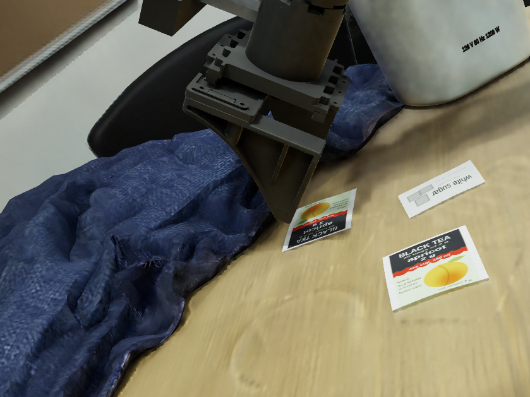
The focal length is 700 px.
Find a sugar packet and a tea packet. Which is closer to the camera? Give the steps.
Sugar packet: pixel (456, 179), depth ≈ 50.1 cm
Tea packet: pixel (338, 208), depth ≈ 56.4 cm
Compare the depths: 50.1 < 56.4
Answer: sugar packet
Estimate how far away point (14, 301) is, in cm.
51.8
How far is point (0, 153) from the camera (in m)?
1.17
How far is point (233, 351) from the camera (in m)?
0.47
